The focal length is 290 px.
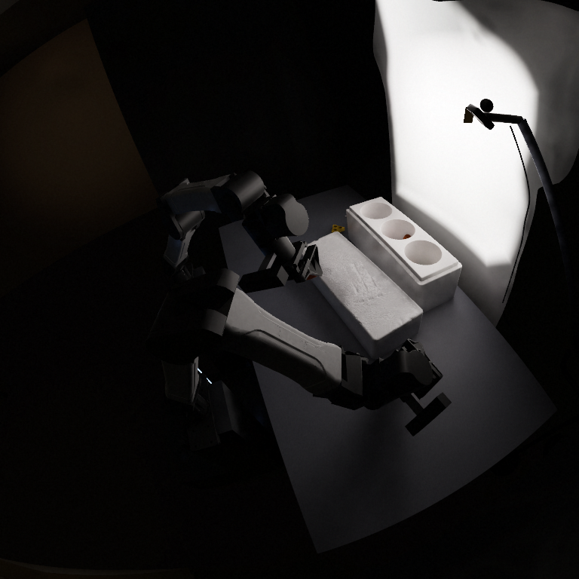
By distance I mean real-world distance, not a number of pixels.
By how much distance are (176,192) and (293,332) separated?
0.415 m

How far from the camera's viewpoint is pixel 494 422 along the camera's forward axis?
462 mm

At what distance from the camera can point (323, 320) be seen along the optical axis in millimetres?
759

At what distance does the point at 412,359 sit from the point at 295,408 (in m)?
0.318

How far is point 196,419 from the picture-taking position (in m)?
0.600

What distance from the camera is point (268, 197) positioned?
49.4 cm

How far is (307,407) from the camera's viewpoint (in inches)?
23.63

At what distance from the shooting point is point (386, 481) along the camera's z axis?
0.451 m

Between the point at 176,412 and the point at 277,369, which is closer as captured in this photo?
the point at 277,369

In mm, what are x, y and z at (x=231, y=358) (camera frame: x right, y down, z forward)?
(-252, 301, 1231)

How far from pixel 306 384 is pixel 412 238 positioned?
523mm

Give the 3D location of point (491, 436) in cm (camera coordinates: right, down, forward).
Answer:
(41.6, 30.3, 44.4)

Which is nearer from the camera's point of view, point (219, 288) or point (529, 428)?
point (219, 288)

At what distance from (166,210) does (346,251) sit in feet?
1.609

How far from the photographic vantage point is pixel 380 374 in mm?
398

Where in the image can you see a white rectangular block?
(342, 279)

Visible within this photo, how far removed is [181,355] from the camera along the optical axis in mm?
332

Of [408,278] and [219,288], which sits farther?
[408,278]
